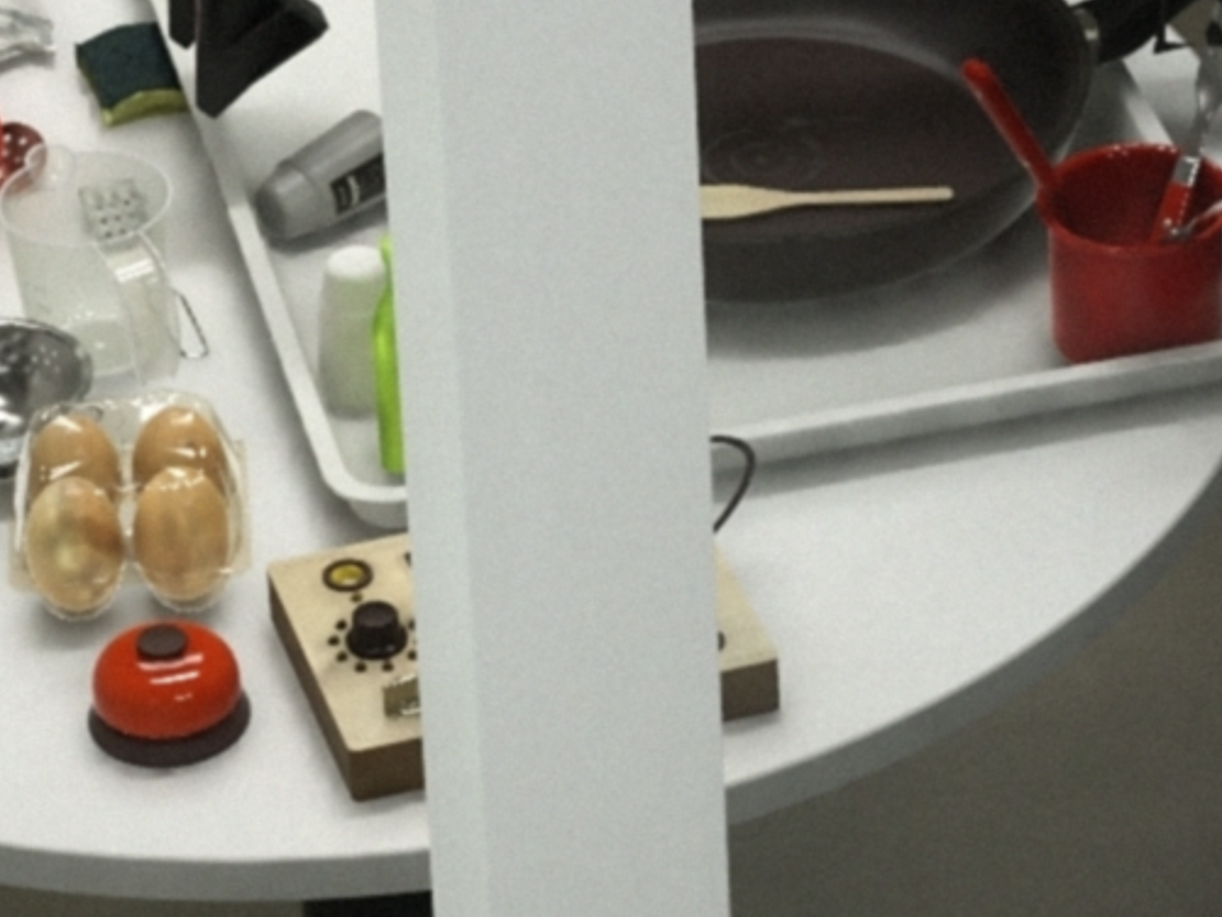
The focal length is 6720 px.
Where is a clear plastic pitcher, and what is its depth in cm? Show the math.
Position in the image: (74, 282)
Endpoints: (12, 269), (168, 261)
Apparent size = sqrt((168 - 12)^2 + (269 - 261)^2) = 156 px
Real size: about 7.3 cm
Distance = focal length * real size / apparent size = 6720 * 7.3 / 156 = 314.5 cm
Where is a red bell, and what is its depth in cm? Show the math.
Position in the image: (160, 678)
Endpoints: (93, 694), (246, 694)
Apparent size = 246 - 93 = 153 px
Real size: about 7.0 cm
Distance = focal length * real size / apparent size = 6720 * 7.0 / 153 = 307.5 cm
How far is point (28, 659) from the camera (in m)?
2.997
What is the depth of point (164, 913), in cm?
399.5
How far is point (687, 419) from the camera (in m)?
1.580
